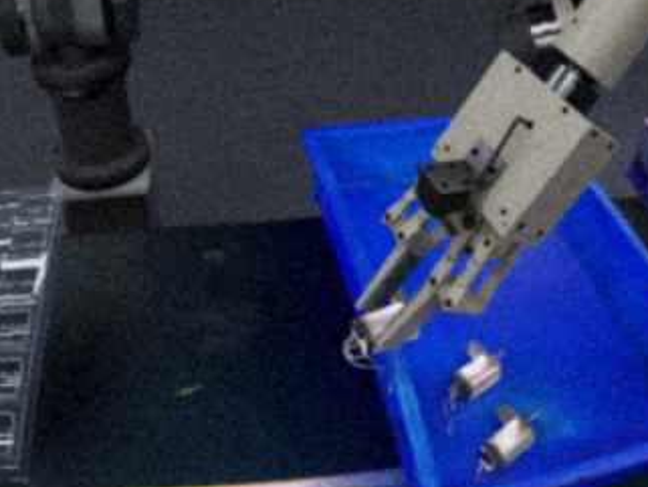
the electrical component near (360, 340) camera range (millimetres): 440
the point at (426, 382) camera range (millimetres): 547
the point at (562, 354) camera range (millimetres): 576
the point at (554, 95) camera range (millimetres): 336
